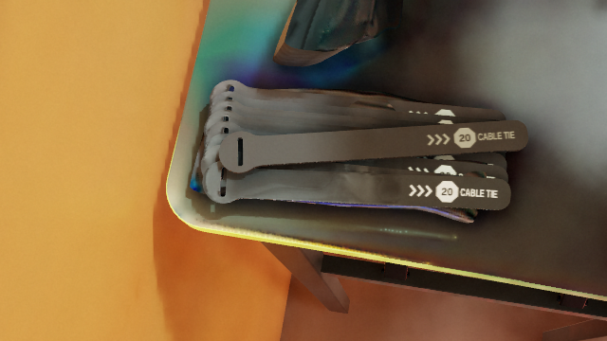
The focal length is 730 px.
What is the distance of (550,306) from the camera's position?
0.69 meters

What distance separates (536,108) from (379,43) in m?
0.12

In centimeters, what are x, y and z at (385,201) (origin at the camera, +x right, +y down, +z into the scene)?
(5.4, 2.0, 47.8)

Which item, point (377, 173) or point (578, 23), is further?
point (578, 23)

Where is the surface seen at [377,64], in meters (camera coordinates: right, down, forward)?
(0.053, -0.076, 0.523)

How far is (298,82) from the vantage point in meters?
0.53

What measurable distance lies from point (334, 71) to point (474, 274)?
0.17m

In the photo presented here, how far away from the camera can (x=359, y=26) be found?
0.48 meters

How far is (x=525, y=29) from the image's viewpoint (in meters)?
0.52

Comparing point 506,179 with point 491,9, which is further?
point 491,9

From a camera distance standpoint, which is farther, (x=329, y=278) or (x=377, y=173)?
(x=329, y=278)

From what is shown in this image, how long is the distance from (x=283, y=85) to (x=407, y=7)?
0.11 m

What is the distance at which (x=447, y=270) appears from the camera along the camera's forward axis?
48.3cm

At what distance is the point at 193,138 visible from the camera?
52.4cm

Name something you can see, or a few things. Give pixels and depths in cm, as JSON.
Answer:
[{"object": "grey strips", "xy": [432, 187], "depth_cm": 47.4}]

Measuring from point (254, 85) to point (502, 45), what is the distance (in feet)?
0.58

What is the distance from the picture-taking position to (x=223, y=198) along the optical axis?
0.49 meters

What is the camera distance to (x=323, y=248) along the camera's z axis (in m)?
0.49
